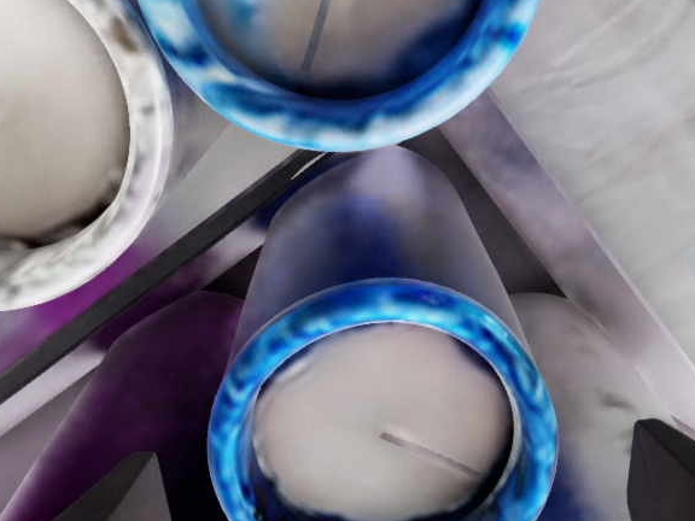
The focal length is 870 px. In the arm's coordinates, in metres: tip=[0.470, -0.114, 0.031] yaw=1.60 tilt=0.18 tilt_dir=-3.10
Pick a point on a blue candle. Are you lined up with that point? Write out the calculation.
Blue candle: pixel (431, 345)
Where the gripper would land: (391, 406)
Offset right in the image ≈ 0.006 m
Offset up in the image ≈ 0.010 m
Image right, in the arm's axes = (cos(yaw), sin(yaw)) = (cos(1.60), sin(1.60)) = (-0.029, 1.000)
Image up, in the arm's axes = (-sin(yaw), cos(yaw)) = (-1.000, -0.029)
Move = offset right × image right + offset up × image up = 0.006 × (-0.029, 1.000) + 0.010 × (-1.000, -0.029) = (-0.010, 0.006) m
Target = tip + move = (0.470, -0.114) + (-0.010, 0.006) = (0.460, -0.108) m
Length of the move = √((-0.010)² + 0.006²) = 0.012 m
Lined up (within 0.02 m)? 0.012 < 0.02, so yes
